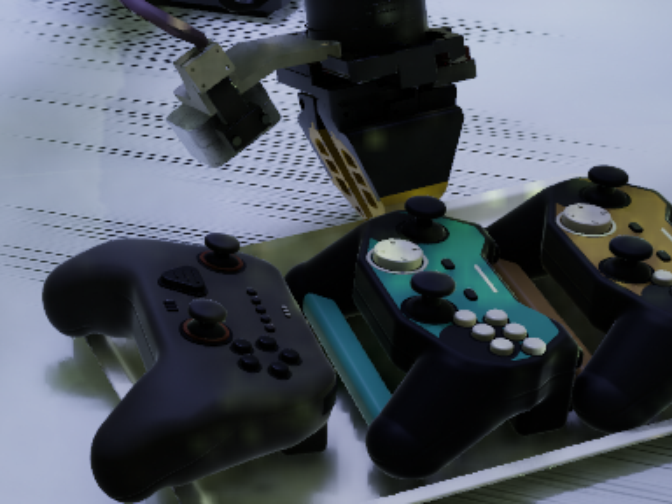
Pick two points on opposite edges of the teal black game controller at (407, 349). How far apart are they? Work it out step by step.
Physical span ≈ 8.0 cm
Edges: (343, 381), (517, 297)
Span in the image = √((517 - 343)² + (381 - 297)²) = 193 px
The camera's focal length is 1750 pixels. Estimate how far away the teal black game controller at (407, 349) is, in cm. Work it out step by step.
Depth = focal length × physical span / span in the image = 1750 × 8.0 / 193 = 72.5 cm
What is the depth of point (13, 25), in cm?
114.9
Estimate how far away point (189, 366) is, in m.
0.67
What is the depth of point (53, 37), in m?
1.13
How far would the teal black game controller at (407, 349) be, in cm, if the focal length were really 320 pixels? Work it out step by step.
Depth = focal length × physical span / span in the image = 320 × 8.0 / 193 = 13.3 cm
